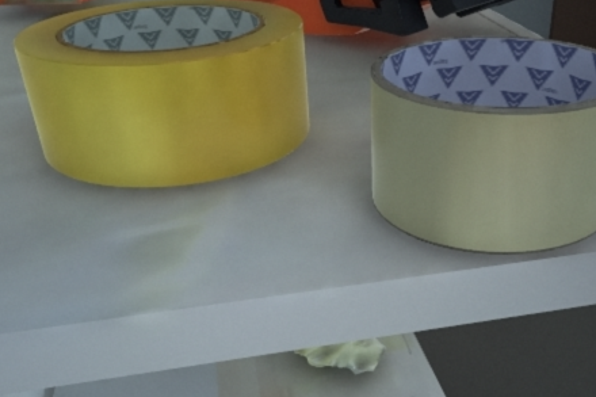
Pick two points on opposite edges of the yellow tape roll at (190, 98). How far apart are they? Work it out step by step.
True size ≈ 10.2 cm
Edges: (30, 103), (305, 82)
Size in the image = √((305 − 30)² + (103 − 82)²) = 276 px
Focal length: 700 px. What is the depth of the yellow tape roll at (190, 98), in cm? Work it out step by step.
Distance = focal length × true size ÷ size in the image = 700 × 10.2 ÷ 276 = 25.9 cm
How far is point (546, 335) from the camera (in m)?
1.73
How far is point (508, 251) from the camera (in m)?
0.21
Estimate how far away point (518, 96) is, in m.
0.26
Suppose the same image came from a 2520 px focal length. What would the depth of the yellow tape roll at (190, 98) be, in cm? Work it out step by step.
Distance = focal length × true size ÷ size in the image = 2520 × 10.2 ÷ 276 = 93.1 cm
